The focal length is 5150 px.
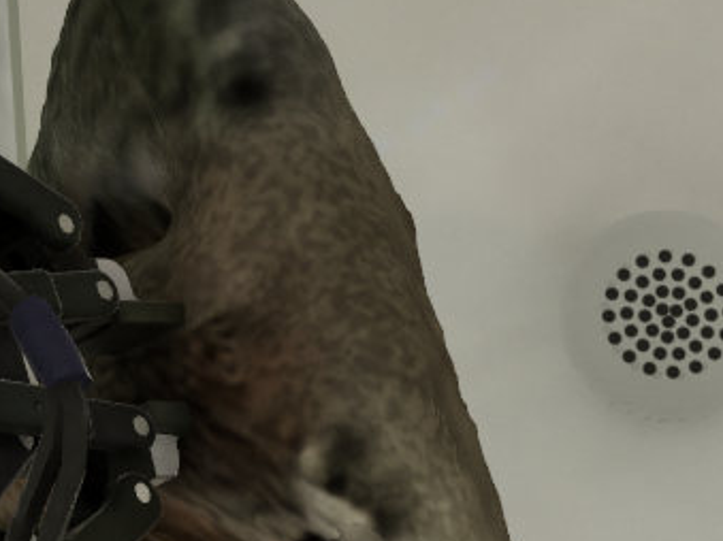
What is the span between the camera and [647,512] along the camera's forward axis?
2521 mm

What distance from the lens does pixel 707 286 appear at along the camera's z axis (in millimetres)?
2555

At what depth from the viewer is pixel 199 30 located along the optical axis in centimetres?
132.9

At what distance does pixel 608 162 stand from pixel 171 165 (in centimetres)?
123.4

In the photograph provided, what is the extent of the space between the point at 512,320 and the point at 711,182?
0.124 metres

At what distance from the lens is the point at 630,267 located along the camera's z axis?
2.556 meters

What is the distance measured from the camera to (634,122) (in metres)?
2.581

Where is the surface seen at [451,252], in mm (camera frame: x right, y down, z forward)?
(44, -9, 2556)

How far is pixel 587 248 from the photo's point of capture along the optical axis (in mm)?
2558

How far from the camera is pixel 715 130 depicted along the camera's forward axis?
2.581 meters

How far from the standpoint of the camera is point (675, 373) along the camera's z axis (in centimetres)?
254.0

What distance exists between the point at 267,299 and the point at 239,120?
2.05 inches

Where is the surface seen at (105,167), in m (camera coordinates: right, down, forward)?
(-0.071, -0.029, 1.434)

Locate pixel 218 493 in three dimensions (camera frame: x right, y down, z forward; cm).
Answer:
(-3.6, 5.6, 129.0)

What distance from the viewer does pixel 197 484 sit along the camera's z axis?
4.249ft
